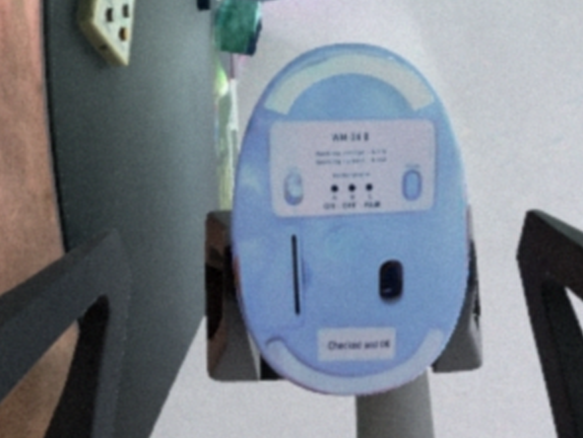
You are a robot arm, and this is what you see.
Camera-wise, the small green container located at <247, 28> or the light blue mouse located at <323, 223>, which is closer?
The light blue mouse
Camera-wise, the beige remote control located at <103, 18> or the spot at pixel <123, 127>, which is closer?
The beige remote control located at <103, 18>
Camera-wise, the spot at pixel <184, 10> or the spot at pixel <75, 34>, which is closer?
The spot at pixel <75, 34>
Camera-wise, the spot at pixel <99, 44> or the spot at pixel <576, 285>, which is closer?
The spot at pixel <576, 285>
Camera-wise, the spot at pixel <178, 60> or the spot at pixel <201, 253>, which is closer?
The spot at pixel <178, 60>
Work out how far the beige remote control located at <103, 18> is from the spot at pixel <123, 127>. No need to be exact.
Around 3 inches
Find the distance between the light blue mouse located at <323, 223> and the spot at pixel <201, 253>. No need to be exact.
Around 17 inches
